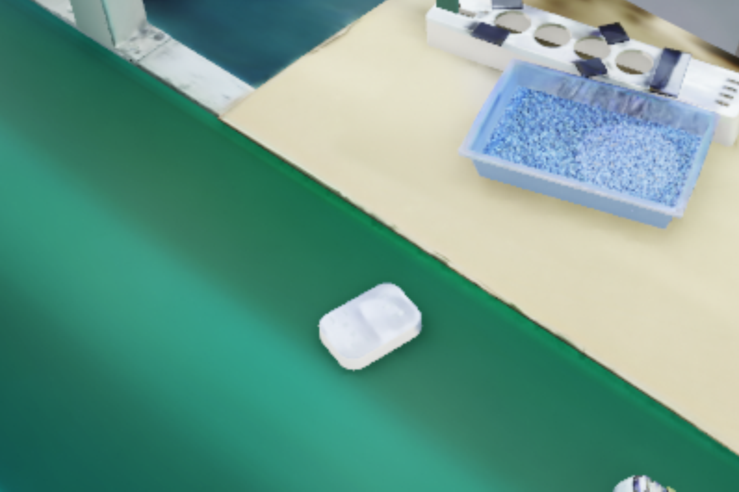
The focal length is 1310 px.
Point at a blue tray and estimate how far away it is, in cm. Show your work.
Position in the image: (563, 192)
Opposite edges: (481, 111), (699, 173)
Span in the image = √((699 - 481)² + (173 - 111)²) = 227 px
Real span ≈ 22.4 cm
Distance = focal length × real span / span in the image = 1310 × 22.4 / 227 = 129.3 cm
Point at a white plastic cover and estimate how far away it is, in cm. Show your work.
Position in the image: (372, 322)
Opposite edges: (328, 350), (411, 300)
Span in the image = √((411 - 328)² + (350 - 300)²) = 97 px
Real span ≈ 8.5 cm
Distance = focal length × real span / span in the image = 1310 × 8.5 / 97 = 114.8 cm
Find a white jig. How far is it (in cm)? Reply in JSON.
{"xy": [487, 39], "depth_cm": 136.9}
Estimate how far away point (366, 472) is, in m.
1.07
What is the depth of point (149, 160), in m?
1.30
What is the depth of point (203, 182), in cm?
128.0
